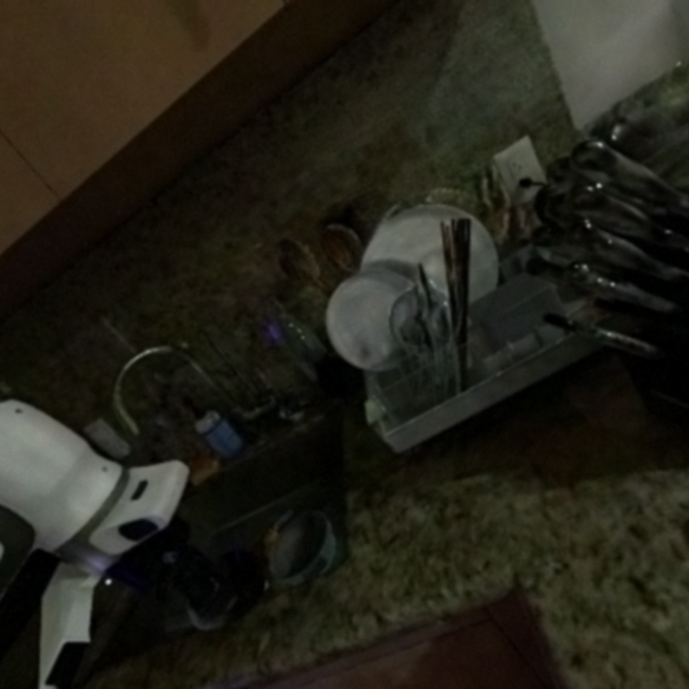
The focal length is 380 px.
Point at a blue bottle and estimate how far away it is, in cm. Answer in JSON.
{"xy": [217, 436], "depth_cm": 96.4}
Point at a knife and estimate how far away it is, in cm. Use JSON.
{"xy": [603, 216], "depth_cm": 29.7}
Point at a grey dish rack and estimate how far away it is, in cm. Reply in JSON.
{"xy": [393, 405], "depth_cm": 52.1}
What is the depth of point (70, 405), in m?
1.039
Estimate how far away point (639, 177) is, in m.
0.292
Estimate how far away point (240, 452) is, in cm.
99.3
